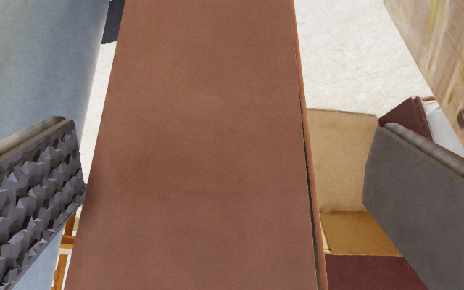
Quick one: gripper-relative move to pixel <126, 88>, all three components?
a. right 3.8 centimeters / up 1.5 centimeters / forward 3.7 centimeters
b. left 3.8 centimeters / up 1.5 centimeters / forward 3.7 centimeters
b
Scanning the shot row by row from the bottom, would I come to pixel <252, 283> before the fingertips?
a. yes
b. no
a
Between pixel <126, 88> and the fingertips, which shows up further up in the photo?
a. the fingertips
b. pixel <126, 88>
b
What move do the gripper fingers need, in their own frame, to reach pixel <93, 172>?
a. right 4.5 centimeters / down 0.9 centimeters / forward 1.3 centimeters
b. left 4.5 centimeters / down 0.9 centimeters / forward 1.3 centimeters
b
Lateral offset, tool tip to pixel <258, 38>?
right 1.4 centimeters
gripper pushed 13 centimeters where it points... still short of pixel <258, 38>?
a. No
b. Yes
a
